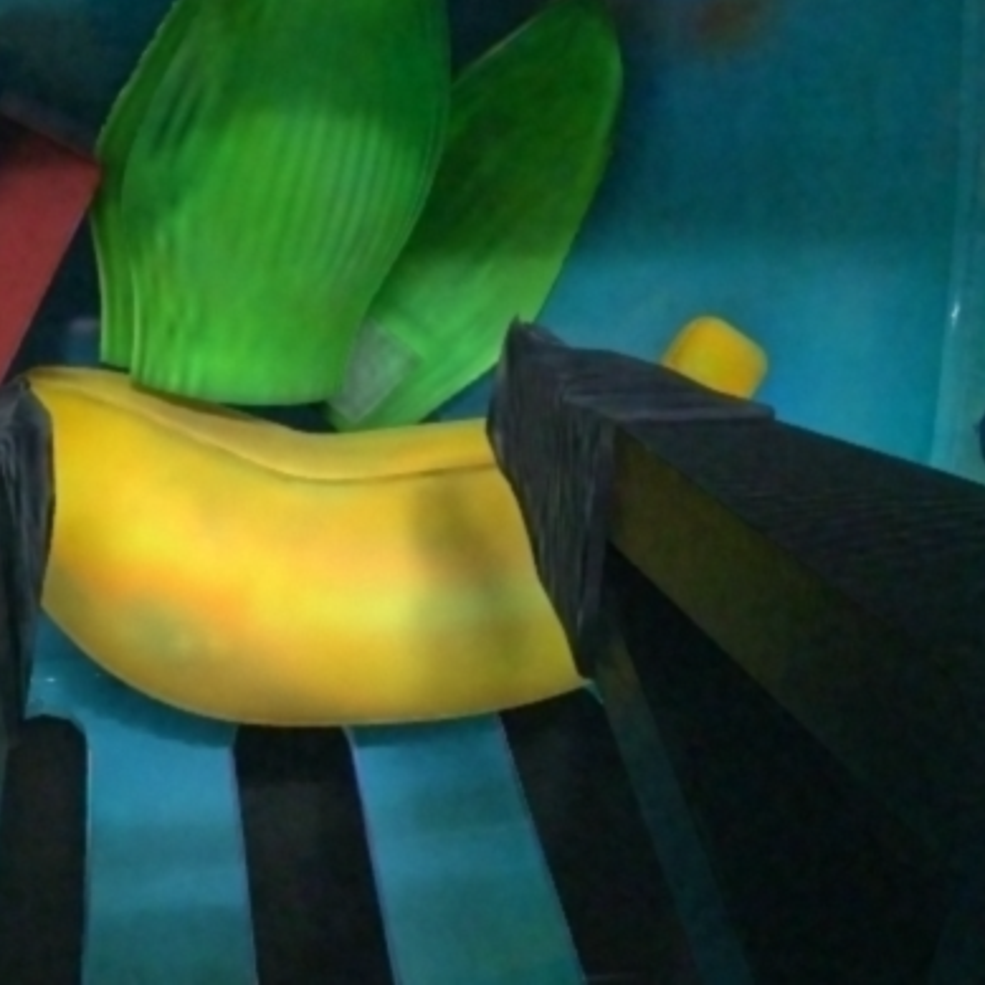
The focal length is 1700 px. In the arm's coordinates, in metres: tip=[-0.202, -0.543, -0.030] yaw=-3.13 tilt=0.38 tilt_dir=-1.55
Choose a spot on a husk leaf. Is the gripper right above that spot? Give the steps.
Husk leaf: pixel (246, 125)
Going straight down, the gripper lands at: (248, 324)
Offset right in the image ≈ 0.000 m
Offset up in the image ≈ 0.022 m
Image right, in the arm's axes = (cos(yaw), sin(yaw)) = (cos(-3.13), sin(-3.13)) = (-1.000, -0.012)
Image up, in the arm's axes = (-sin(yaw), cos(yaw)) = (0.012, -1.000)
Move = offset right × image right + offset up × image up = 0.000 × (-1.000, -0.012) + 0.022 × (0.012, -1.000) = (0.000, -0.022) m
Goal = tip + move = (-0.202, -0.543) + (0.000, -0.022) = (-0.202, -0.565) m
Length of the move = √(0.000² + (-0.022)²) = 0.022 m
Lined up (within 0.02 m)? 0.022 ≥ 0.02, so no
